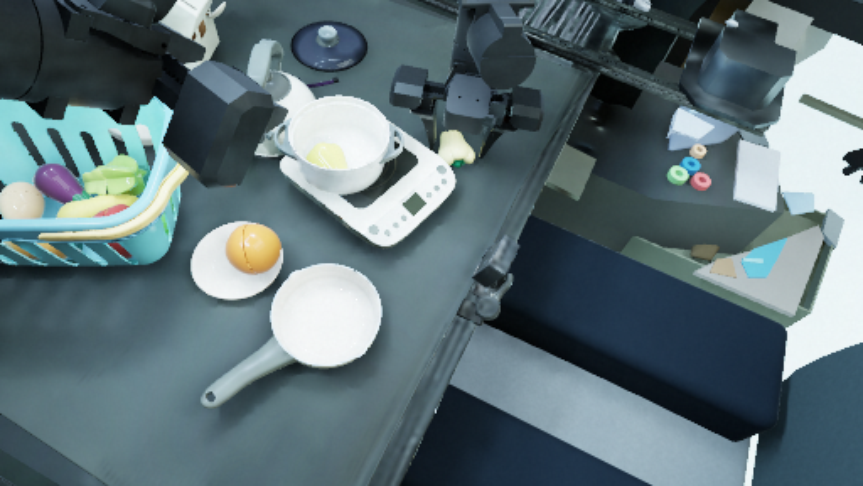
[request] How wide do my fingers need to spread to hold the toy orange @ (258, 247)?
[reply] 0.039 meters.
